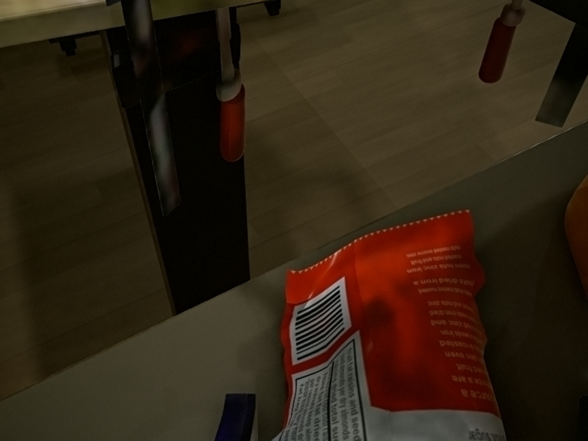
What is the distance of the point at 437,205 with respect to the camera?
21.3cm

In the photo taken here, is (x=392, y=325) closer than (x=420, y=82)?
Yes

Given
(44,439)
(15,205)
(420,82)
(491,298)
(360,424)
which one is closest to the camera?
(360,424)

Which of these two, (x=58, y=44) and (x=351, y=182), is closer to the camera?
(x=351, y=182)

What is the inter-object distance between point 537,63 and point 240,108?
54.14 inches

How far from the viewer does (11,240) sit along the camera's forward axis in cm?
130.6

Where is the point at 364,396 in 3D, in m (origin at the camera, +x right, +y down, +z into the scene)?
(0.015, 0.038, 0.140)

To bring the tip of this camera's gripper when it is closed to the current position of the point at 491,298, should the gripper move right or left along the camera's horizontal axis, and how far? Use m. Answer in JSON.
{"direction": "right", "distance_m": 0.030}

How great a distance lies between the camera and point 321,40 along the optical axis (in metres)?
1.699

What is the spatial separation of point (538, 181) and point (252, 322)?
0.361 ft

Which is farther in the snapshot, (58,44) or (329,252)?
(58,44)

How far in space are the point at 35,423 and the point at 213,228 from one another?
19.67 inches

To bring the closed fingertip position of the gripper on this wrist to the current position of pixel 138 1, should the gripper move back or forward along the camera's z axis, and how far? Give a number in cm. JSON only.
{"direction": "forward", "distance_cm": 20.9}

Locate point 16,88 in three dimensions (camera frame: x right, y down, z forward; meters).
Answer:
(-0.675, -0.321, 1.572)

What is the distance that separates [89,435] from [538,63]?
1.702m

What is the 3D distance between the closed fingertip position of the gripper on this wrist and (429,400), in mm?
26

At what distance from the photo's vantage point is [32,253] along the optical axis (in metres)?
1.287

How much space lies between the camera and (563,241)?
0.205 m

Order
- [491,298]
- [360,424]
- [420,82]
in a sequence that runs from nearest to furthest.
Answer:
[360,424] < [491,298] < [420,82]

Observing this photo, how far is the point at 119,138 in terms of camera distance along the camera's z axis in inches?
58.15

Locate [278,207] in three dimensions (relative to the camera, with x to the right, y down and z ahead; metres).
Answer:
(-0.033, -0.027, 1.365)

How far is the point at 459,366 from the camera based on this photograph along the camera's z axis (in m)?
0.145

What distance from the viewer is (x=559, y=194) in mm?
217

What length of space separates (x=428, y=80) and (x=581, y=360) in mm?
1503

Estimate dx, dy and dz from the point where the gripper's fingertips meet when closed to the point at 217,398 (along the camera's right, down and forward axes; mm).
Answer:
(-49, -1, 10)

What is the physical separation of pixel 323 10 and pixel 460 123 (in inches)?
20.95

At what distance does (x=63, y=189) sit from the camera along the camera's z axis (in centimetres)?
138.6
